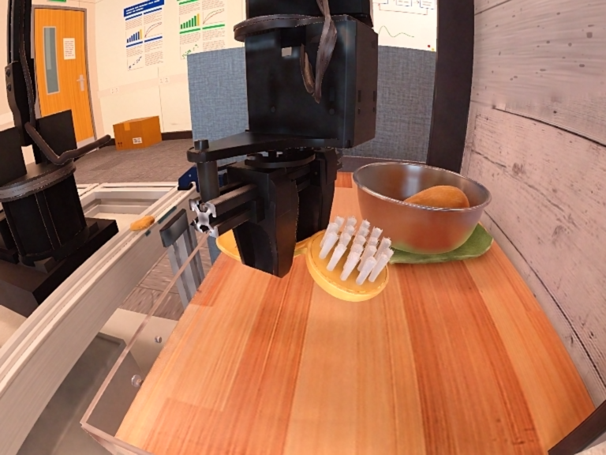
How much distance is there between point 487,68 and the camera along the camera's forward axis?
0.24 meters

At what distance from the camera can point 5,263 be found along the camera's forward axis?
20.9 cm

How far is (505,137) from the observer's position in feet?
0.73

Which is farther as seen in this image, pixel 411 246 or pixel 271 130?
pixel 411 246

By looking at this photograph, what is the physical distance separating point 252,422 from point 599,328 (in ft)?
0.61

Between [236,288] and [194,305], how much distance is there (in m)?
0.03

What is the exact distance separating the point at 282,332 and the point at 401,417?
0.259 feet

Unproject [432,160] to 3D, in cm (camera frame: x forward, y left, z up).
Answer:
(33.6, -15.7, 8.1)

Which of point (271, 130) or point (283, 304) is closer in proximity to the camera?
point (271, 130)

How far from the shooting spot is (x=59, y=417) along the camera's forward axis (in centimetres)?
22.3

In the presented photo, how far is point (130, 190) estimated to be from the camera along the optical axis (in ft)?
1.33

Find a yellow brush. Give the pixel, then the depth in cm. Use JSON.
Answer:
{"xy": [347, 271], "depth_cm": 11.5}

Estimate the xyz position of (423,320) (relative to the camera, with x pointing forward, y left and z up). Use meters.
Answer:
(0.164, -0.072, -0.056)

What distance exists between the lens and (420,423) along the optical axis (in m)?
0.11

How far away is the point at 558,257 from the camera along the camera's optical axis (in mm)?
148

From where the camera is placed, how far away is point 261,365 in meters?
0.14

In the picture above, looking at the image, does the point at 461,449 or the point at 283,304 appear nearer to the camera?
the point at 461,449

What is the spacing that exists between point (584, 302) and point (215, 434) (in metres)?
0.21
